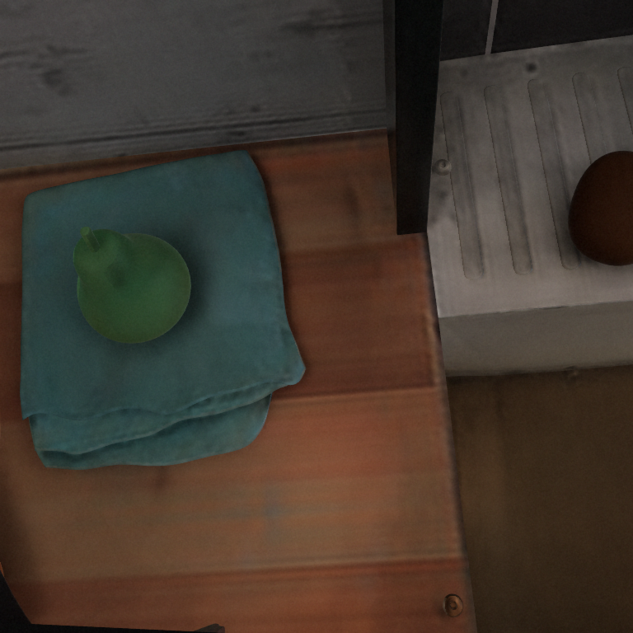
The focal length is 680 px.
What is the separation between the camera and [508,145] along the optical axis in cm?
27.6

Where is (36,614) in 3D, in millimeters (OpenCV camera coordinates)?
(-99, 105, 240)

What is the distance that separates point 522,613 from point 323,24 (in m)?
0.265

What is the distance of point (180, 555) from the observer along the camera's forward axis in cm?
24.0

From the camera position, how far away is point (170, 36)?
0.231 metres

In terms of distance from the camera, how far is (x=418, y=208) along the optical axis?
0.249 meters

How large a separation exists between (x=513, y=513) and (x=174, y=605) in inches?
6.71

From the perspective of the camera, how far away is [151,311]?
0.770 feet

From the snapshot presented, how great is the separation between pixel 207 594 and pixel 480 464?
15.5cm

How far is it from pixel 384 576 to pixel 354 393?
0.064 m

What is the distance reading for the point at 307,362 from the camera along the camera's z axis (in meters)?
0.258

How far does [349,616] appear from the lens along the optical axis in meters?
0.227

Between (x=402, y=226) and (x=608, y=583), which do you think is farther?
(x=608, y=583)

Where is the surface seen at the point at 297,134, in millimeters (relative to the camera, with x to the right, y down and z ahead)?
(-8, -77, 288)

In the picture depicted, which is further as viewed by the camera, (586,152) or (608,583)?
(608,583)

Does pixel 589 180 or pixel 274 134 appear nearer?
pixel 589 180

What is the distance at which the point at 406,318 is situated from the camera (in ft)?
0.848
